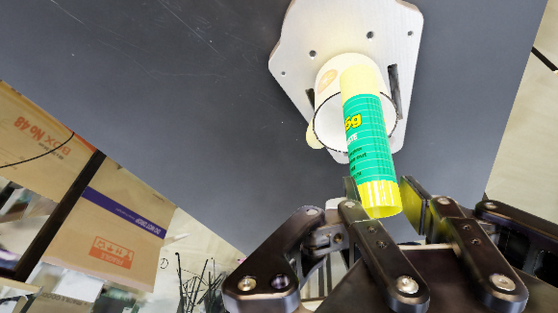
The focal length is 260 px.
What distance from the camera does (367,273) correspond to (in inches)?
3.18

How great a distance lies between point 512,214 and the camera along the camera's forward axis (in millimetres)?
97

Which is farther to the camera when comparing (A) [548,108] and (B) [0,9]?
(A) [548,108]

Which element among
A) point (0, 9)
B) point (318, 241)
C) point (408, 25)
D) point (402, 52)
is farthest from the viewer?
point (0, 9)

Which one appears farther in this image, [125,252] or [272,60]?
[125,252]

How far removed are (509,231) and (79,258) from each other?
157.4 centimetres

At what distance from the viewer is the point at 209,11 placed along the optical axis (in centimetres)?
32.5

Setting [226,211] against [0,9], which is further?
[226,211]

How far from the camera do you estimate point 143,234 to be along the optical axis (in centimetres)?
156.0

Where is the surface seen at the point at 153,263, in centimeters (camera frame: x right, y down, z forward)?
(-68.3, 60.4, 155.2)

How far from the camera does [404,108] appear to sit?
0.37 m

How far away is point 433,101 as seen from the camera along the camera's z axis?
1.241 ft

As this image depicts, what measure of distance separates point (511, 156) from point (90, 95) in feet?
6.47

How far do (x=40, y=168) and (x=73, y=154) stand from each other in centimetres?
14.7

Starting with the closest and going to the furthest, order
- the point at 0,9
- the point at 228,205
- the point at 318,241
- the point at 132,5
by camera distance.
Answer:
the point at 318,241 → the point at 132,5 → the point at 0,9 → the point at 228,205

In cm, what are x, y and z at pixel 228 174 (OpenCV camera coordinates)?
(-9.7, 3.8, 55.2)

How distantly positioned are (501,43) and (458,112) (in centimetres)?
11.0

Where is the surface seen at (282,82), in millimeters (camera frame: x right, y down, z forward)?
(8, -99, 360)

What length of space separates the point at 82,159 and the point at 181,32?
1350 mm

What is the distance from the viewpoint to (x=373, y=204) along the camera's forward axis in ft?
0.49

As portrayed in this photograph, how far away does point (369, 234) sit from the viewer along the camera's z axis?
0.294ft

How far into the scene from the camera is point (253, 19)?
1.068ft

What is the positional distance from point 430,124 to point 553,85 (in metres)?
1.26
